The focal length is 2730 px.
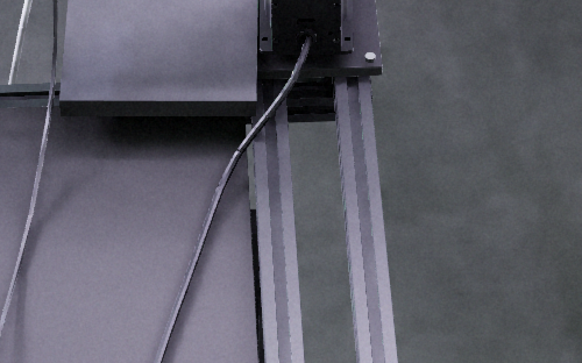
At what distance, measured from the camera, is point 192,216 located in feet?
7.37

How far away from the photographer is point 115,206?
7.398 ft

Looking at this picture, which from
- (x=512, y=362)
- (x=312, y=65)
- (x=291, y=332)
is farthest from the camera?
(x=512, y=362)

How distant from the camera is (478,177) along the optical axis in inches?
128.80

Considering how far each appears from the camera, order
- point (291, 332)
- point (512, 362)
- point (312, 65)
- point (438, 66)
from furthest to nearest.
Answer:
point (438, 66)
point (512, 362)
point (312, 65)
point (291, 332)

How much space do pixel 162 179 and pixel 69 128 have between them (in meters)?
0.10

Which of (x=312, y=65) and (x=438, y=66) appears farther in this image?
(x=438, y=66)

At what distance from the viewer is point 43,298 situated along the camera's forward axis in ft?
7.17

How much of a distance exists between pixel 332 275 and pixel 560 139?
0.36 m

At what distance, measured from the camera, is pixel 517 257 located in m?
3.18

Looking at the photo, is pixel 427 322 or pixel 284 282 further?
pixel 427 322

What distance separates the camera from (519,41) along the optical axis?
3436 millimetres

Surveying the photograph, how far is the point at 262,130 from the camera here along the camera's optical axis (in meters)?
2.28

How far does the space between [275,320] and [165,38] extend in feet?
1.03

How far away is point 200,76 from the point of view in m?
2.30

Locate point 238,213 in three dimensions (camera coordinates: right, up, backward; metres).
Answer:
(-0.044, -0.026, -2.250)

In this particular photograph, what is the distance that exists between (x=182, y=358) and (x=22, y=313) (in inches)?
5.38

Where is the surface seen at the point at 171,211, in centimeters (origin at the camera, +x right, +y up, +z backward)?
(-9.8, -2.4, -225.1)

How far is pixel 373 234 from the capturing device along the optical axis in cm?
220.1

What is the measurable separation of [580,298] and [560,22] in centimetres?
46.5

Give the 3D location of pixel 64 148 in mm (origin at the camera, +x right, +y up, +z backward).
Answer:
(-191, 28, -2301)

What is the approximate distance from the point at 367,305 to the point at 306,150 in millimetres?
1162

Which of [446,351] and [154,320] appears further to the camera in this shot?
[446,351]
